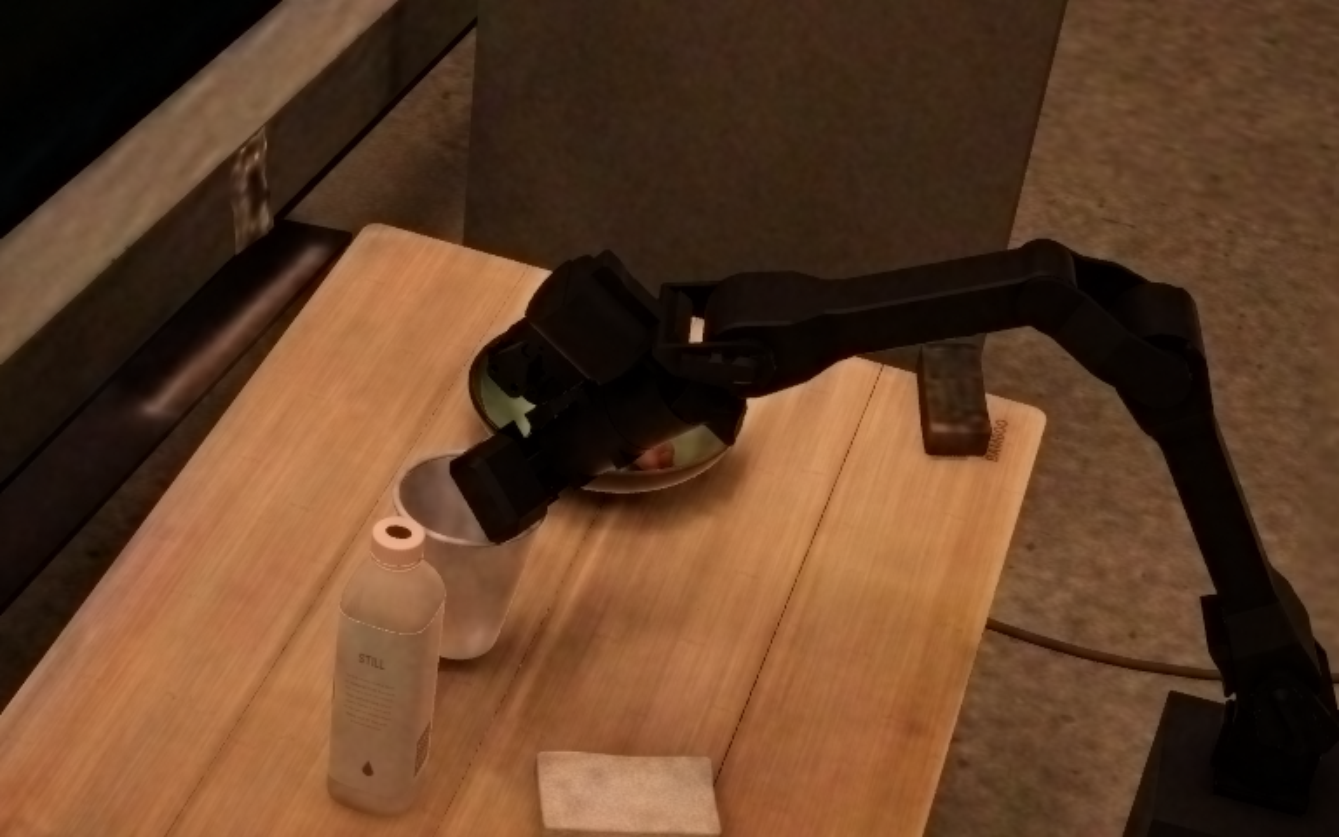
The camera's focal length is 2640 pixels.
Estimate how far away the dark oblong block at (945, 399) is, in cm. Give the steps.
Actual size ~ 5.3 cm
Endpoints: (918, 402), (984, 396)
Size in pixels = sqrt((984 - 918)**2 + (402 - 396)**2) = 66 px
Depth = focal length * actual size / size in pixels = 2640 * 5.3 / 66 = 212.0 cm
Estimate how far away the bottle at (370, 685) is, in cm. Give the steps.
Actual size ~ 6.6 cm
Endpoints: (333, 681), (435, 692)
Size in pixels = sqrt((435 - 333)**2 + (692 - 681)**2) = 103 px
Depth = focal length * actual size / size in pixels = 2640 * 6.6 / 103 = 169.2 cm
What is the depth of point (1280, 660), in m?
1.72
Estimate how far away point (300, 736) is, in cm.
173.1
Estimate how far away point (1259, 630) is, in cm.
172.0
